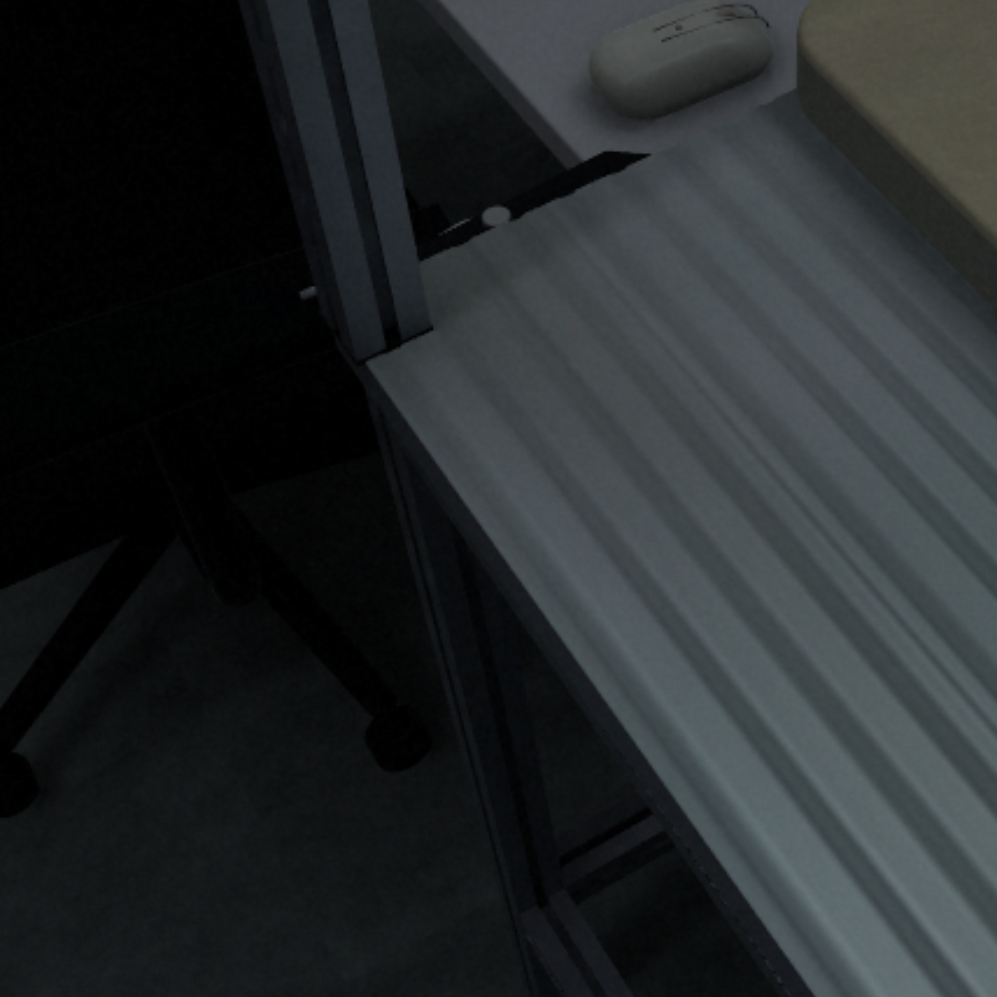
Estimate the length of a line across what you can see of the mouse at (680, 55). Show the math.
Real size ≈ 5.8 cm
Edge pixels: (663, 11), (699, 102)
Apparent size = √((699 − 663)² + (102 − 11)²) = 98 px
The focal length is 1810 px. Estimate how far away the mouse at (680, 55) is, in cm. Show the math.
Depth = focal length × real size / apparent size = 1810 × 5.8 / 98 = 107.1 cm
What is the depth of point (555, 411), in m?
0.814
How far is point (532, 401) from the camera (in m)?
0.818
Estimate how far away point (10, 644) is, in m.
1.791
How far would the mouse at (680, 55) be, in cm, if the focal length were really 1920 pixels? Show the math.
Depth = focal length × real size / apparent size = 1920 × 5.8 / 98 = 113.6 cm
